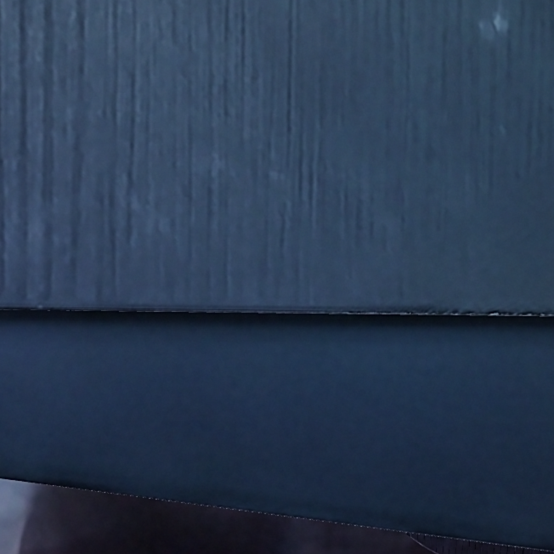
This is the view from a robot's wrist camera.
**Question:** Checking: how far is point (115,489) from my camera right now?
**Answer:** 18.4 centimeters or so.

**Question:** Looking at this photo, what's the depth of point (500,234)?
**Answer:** Depth: 18.3 centimeters.

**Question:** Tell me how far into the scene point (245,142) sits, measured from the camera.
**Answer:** 17.9 centimeters.

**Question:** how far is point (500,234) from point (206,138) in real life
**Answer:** Roughly 5.5 centimeters in a straight line.

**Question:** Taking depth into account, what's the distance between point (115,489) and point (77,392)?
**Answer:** Straight line: 1.9 centimeters.

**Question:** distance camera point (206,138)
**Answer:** Depth: 17.8 centimeters.

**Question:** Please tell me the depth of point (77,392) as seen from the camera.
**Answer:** I'd say 18.3 centimeters.

